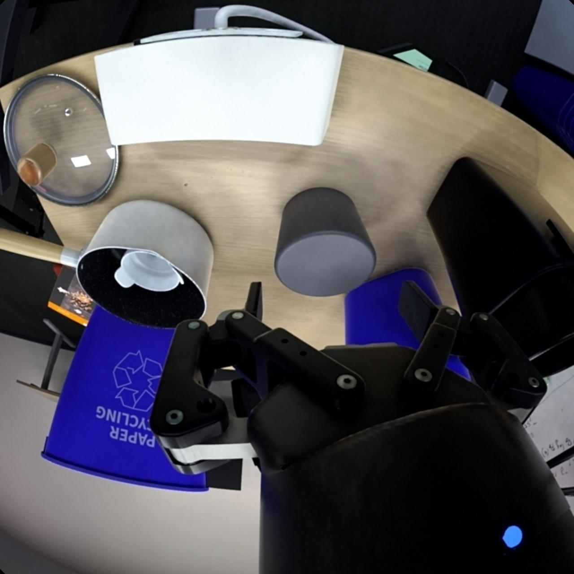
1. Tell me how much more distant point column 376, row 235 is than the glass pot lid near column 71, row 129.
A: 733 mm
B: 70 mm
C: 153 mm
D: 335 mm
C
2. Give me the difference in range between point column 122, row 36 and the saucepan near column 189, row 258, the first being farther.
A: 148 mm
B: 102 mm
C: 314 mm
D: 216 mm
D
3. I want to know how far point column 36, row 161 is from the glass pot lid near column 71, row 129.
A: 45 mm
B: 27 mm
A
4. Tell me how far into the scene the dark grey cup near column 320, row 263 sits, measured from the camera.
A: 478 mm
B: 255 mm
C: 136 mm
B
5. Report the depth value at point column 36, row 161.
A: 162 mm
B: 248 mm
A
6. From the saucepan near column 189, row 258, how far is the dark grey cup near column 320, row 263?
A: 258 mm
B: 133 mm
B
